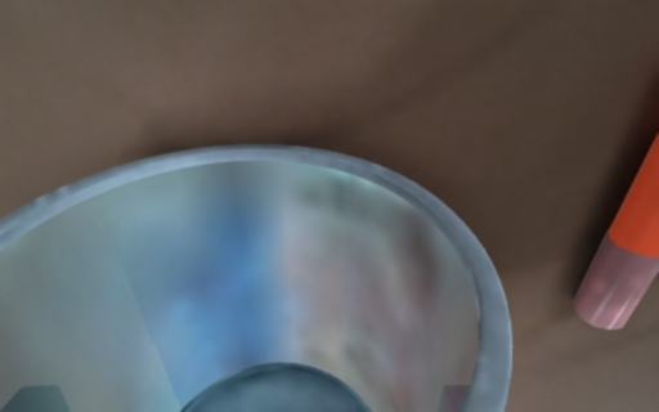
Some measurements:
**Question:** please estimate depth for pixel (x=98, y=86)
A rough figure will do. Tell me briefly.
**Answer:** Pixel (x=98, y=86) lies at roughly 9 centimeters from the camera.

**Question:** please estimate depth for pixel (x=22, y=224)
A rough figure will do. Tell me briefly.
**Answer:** Pixel (x=22, y=224) lies at roughly 7 centimeters from the camera.

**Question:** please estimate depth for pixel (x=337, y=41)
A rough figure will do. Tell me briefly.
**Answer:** Pixel (x=337, y=41) lies at roughly 8 centimeters from the camera.

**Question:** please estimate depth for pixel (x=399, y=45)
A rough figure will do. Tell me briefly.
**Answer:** Pixel (x=399, y=45) lies at roughly 8 centimeters from the camera.

